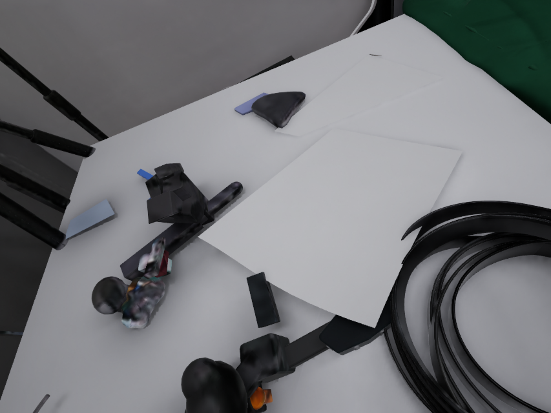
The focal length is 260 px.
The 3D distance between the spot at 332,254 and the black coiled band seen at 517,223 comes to seventeen centimetres.
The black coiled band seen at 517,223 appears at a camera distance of twenty-two centimetres.
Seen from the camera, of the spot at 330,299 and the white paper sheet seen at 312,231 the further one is the white paper sheet seen at 312,231.
